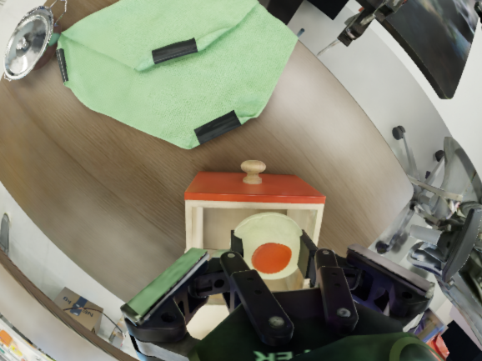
[request] how far is the pot at (42, 62) off the gripper centerline, left or right? In centimeters, please. A rough figure will do.
[reply] Around 28 cm to the left.
[request] how much sideways and how much vertical for the gripper to target the steel pot lid at (25, 38)
In centimeters, please. A rough figure will do.
[reply] The move is 30 cm to the left and 23 cm up.
[request] How do I get my jaws over to the green cloth at (117, 58)? Need all three directions. In centimeters, please. A rough figure will do.
[reply] Move the gripper 16 cm to the left, 18 cm up and 9 cm forward.
